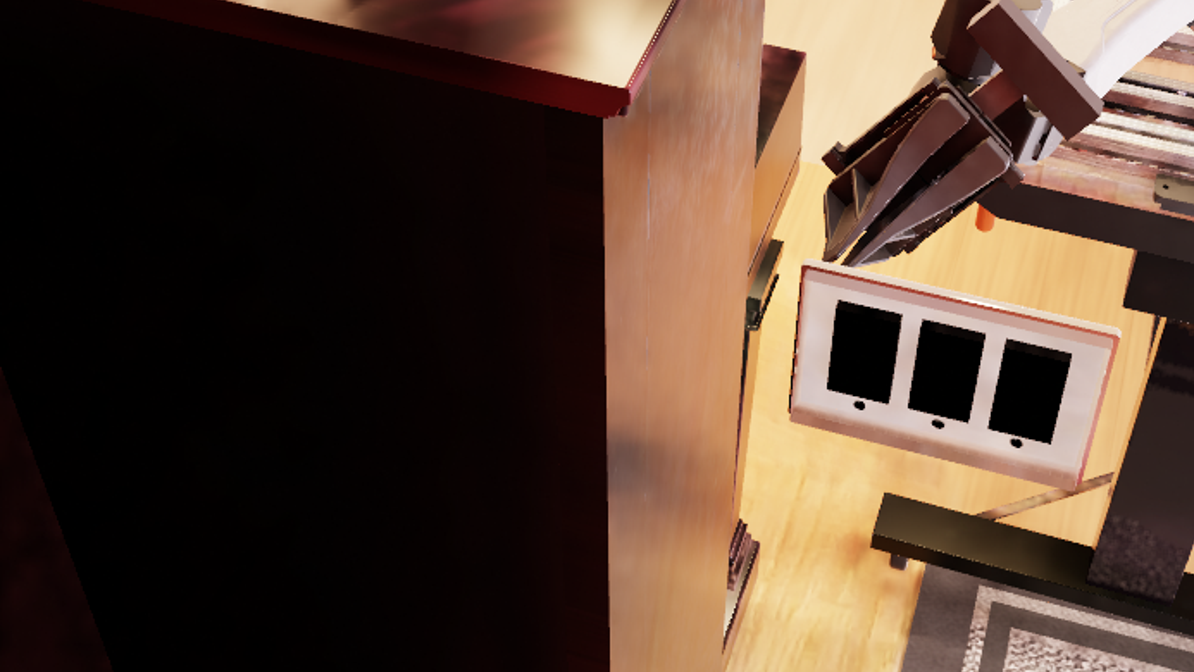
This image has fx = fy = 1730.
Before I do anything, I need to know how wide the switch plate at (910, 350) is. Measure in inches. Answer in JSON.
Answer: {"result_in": 6.8}
